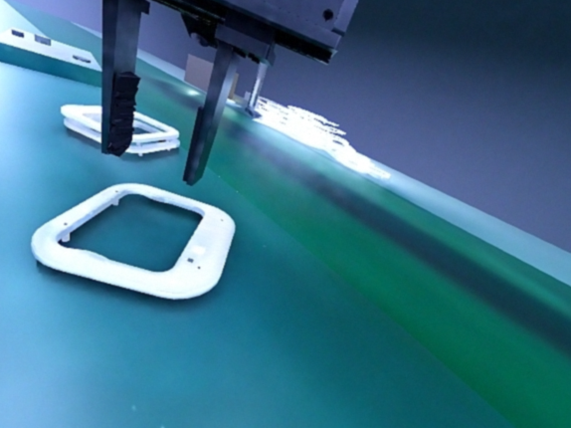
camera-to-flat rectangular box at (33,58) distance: 36.7cm
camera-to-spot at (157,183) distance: 21.3cm
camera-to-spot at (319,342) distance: 13.3cm
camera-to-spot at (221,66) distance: 12.7cm
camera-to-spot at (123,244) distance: 13.9cm
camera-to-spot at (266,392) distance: 10.2cm
